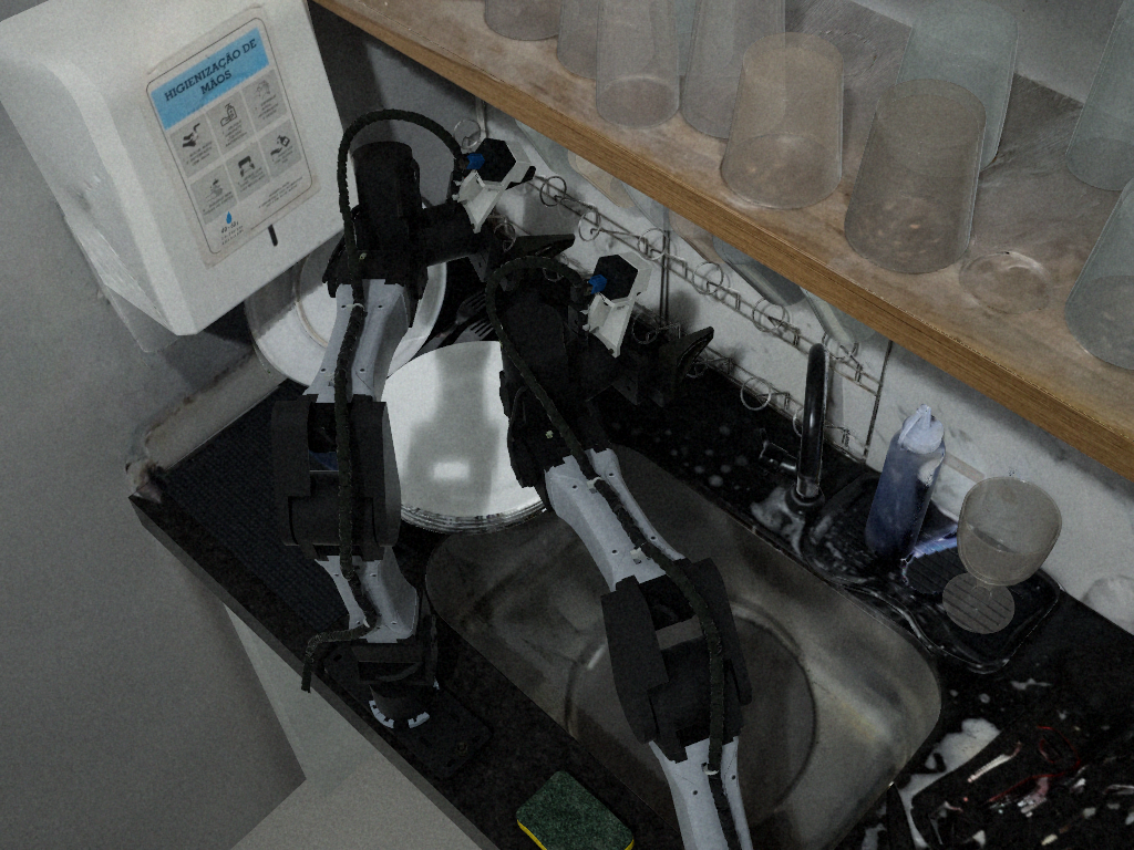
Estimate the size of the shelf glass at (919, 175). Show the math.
Real size ~ 13.5 cm
Edges: (896, 270), (944, 80)
Apparent size = sqrt((944 - 896)**2 + (270 - 80)**2) = 196 px
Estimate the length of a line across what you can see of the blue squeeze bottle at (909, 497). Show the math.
Real size ~ 5.7 cm
Edges: (877, 488), (928, 503)
Apparent size = sqrt((928 - 877)**2 + (503 - 488)**2) = 53 px
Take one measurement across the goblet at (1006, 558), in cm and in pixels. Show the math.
Real size ~ 8.1 cm
Edges: (957, 542), (1037, 569)
Apparent size = sqrt((1037 - 957)**2 + (569 - 542)**2) = 84 px
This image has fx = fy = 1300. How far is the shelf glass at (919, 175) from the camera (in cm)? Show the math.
Distance from the camera = focal length * real size / apparent size = 1300 * 13.5 / 196 = 89.5 cm
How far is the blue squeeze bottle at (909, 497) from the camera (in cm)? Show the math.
Distance from the camera = focal length * real size / apparent size = 1300 * 5.7 / 53 = 139.8 cm
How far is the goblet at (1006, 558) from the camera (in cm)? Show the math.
Distance from the camera = focal length * real size / apparent size = 1300 * 8.1 / 84 = 125.4 cm
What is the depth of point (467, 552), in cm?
159.0
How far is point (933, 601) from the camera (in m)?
1.430
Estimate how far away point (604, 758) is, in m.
1.514
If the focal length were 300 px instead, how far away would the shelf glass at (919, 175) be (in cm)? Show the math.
Distance from the camera = focal length * real size / apparent size = 300 * 13.5 / 196 = 20.7 cm
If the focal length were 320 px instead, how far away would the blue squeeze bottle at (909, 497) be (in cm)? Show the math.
Distance from the camera = focal length * real size / apparent size = 320 * 5.7 / 53 = 34.4 cm
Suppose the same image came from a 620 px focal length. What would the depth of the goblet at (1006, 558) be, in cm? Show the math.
Distance from the camera = focal length * real size / apparent size = 620 * 8.1 / 84 = 59.8 cm
